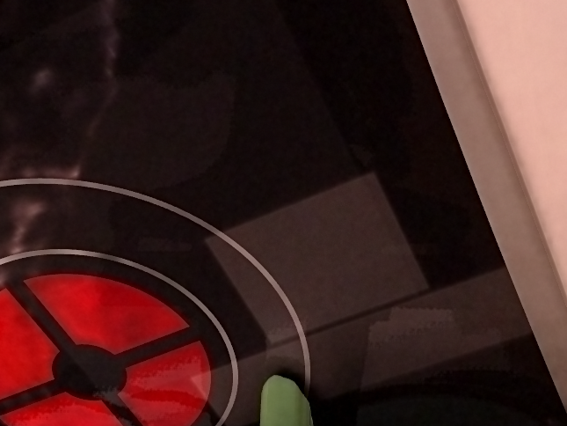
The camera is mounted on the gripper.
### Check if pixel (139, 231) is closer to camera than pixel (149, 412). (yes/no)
Yes

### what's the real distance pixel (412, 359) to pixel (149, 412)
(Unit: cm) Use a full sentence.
The real-world distance between pixel (412, 359) and pixel (149, 412) is approximately 5.7 centimeters.

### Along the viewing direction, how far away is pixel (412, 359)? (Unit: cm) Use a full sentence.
In camera coordinates, pixel (412, 359) has a depth of 15.2 centimeters.

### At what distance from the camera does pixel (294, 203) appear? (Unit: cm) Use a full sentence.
Pixel (294, 203) has a depth from the camera of 13.3 centimeters.

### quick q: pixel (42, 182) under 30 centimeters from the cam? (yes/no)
Yes

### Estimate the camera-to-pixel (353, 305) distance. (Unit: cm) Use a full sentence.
The z-distance from the camera to pixel (353, 305) is 14.5 centimeters.

